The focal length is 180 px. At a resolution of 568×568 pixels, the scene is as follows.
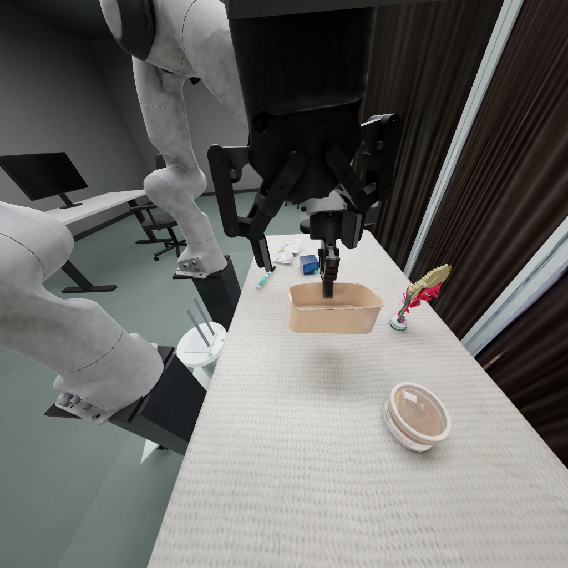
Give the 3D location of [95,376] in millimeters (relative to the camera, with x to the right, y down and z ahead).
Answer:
(-352, 173, 341)

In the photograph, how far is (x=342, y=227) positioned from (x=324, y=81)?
0.122 meters

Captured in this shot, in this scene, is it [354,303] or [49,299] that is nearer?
[49,299]

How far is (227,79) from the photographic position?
1.108 ft

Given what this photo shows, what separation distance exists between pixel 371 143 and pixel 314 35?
82 millimetres

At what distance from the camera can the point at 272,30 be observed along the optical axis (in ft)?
0.257

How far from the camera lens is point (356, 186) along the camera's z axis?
0.144 metres

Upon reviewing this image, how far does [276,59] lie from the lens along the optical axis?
8.4cm

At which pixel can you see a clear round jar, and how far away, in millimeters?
(411, 442), 293 millimeters

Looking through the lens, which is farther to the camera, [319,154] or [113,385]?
[113,385]

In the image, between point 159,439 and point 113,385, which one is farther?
point 159,439

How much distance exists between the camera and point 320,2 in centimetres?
5.9

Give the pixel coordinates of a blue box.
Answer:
(309, 263)

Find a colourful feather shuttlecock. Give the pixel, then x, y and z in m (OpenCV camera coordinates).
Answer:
(434, 278), at (0.344, -0.012, 0.416)

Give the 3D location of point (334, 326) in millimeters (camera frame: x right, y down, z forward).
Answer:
(88, 75, 318)

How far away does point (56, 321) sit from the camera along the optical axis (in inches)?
10.64

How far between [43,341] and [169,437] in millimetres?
432

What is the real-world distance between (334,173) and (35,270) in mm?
405

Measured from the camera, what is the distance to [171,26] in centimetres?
33.0

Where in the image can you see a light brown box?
(345,303)

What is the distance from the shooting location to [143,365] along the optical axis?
0.411 meters
